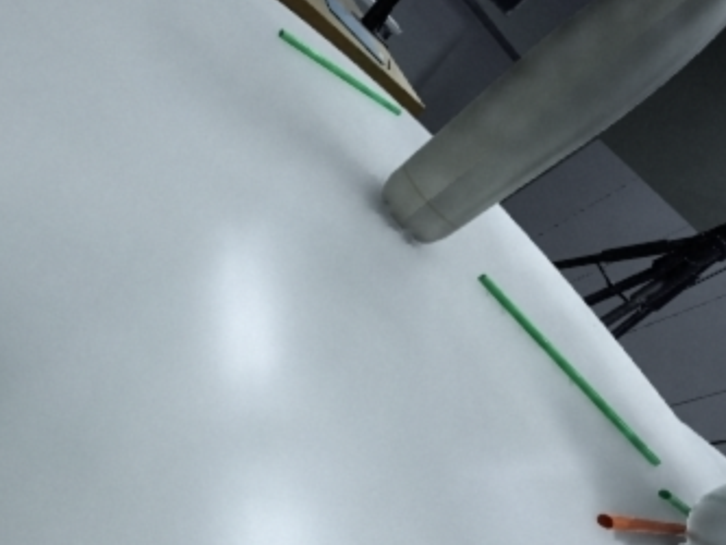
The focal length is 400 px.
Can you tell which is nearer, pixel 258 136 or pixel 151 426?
pixel 151 426

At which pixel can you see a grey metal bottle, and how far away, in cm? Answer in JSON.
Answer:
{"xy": [541, 103], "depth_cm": 29.6}

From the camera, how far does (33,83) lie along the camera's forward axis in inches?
4.93

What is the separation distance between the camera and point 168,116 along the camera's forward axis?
18.4 centimetres

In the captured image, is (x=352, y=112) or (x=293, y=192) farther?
(x=352, y=112)

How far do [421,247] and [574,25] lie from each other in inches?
6.26

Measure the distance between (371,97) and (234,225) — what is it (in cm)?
45.0

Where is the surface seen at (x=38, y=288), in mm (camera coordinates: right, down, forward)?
(-89, 4, 88)

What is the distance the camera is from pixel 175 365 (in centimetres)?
11.1

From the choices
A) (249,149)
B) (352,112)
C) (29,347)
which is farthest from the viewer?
(352,112)

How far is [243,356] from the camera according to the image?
136 mm

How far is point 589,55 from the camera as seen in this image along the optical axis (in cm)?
28.5

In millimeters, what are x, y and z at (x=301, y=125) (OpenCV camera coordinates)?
(-56, -114, 320)

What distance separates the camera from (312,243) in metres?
0.224

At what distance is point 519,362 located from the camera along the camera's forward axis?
14.69 inches

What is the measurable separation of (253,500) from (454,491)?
0.112 metres

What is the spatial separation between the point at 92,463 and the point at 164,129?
0.503ft

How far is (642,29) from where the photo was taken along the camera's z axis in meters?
0.279
